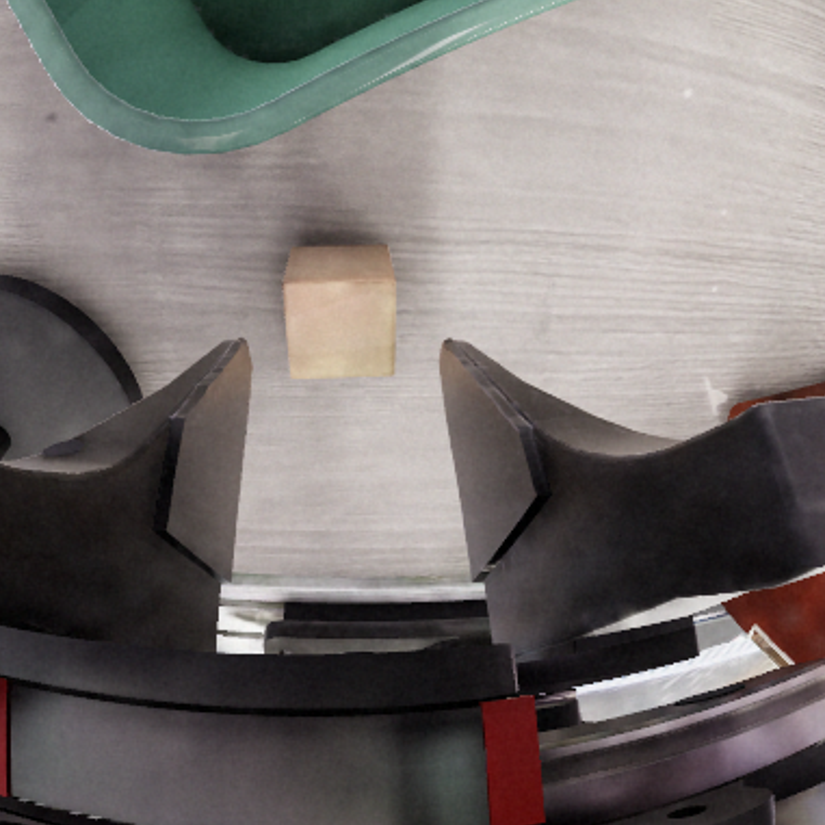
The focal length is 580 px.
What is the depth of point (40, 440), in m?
0.181
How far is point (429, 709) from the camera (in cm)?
2.5
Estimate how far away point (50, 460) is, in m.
0.068
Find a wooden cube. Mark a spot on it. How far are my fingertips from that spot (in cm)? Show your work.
Where the fingertips would meet: pixel (343, 333), depth ≈ 14.2 cm
Wooden cube: pixel (360, 286), depth ≈ 15.0 cm
Forward = object depth - fingertip depth = 15.0 - 14.2 = 0.8 cm
Right of the fingertips ≈ 0.4 cm
Down from the fingertips ≈ -1.2 cm
Straight-line distance = sqrt(forward^2 + right^2 + down^2) = sqrt(0.8^2 + 0.4^2 + (-1.2)^2) = 1.5 cm
